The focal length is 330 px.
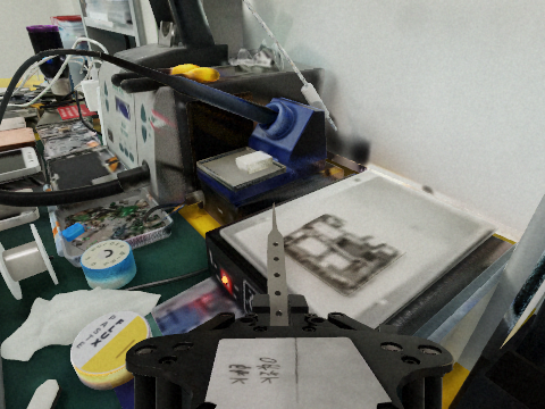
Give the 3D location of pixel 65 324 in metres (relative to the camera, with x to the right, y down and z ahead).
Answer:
(-0.147, 0.085, 0.230)

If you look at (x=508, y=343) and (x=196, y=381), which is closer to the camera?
(x=196, y=381)

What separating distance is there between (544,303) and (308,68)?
0.354 m

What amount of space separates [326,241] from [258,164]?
0.390 feet

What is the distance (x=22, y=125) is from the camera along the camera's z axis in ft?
1.681

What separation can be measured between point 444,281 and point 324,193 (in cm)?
12.4

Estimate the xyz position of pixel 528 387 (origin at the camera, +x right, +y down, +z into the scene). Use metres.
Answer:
(0.115, 0.083, 0.151)

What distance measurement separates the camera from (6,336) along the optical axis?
231 mm

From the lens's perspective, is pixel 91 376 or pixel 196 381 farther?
pixel 91 376

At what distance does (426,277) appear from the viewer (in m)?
0.218

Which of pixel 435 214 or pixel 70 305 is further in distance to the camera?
pixel 435 214

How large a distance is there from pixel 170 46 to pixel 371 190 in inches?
10.97

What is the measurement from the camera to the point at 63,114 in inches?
24.03

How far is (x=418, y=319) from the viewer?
0.651ft

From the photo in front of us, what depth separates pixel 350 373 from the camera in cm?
8.1

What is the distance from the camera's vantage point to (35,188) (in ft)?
1.357

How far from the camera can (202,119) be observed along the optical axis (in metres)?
0.332
